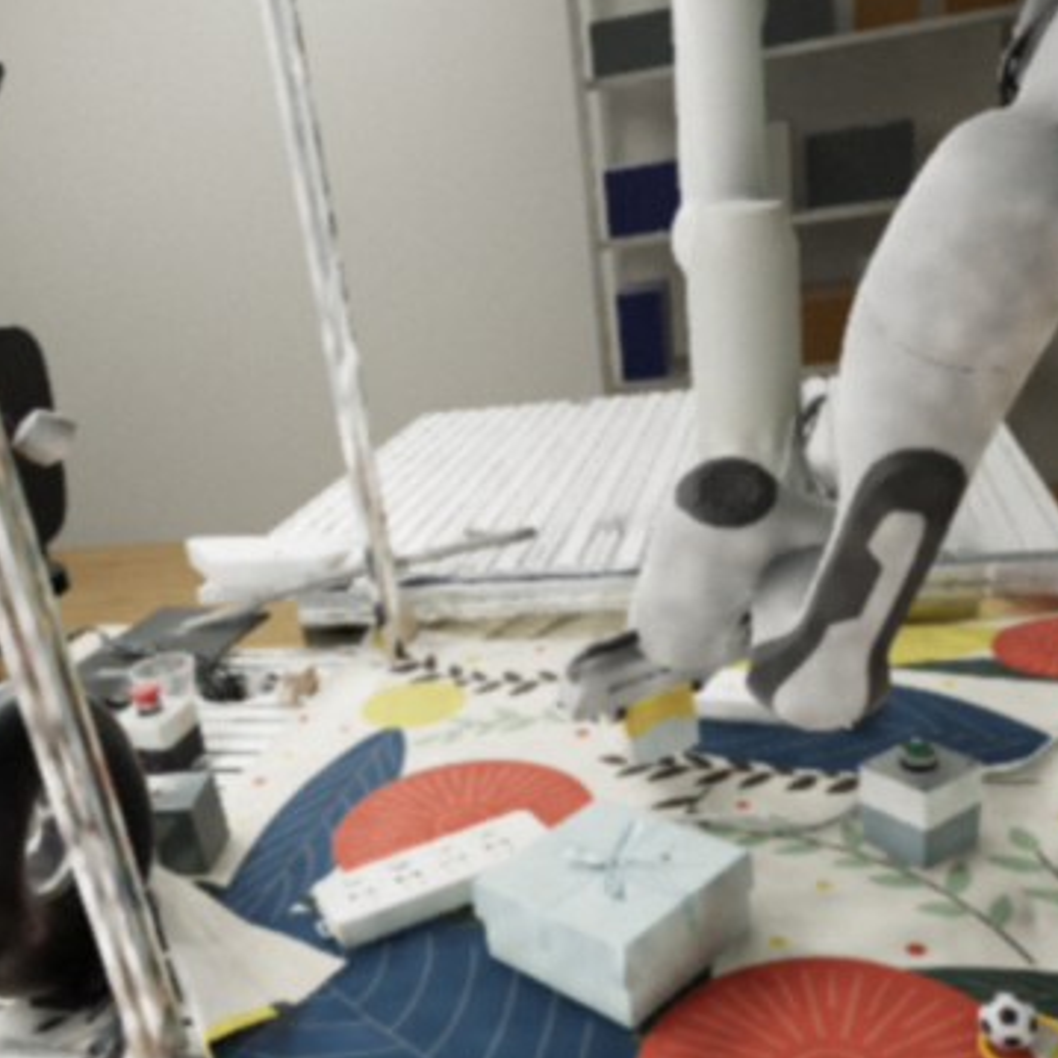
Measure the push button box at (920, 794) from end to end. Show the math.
Actual size ≈ 10.4 cm
Edge pixels: (917, 869), (923, 739)
Size in the image = sqrt((923 - 917)^2 + (869 - 739)^2) = 130 px
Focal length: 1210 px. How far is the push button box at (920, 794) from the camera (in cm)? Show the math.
Depth = focal length * actual size / size in the image = 1210 * 10.4 / 130 = 96.8 cm
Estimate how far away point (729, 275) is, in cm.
145.7
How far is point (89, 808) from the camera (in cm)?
79.8
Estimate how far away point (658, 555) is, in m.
0.910
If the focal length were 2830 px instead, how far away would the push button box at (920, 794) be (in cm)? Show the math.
Depth = focal length * actual size / size in the image = 2830 * 10.4 / 130 = 226.4 cm
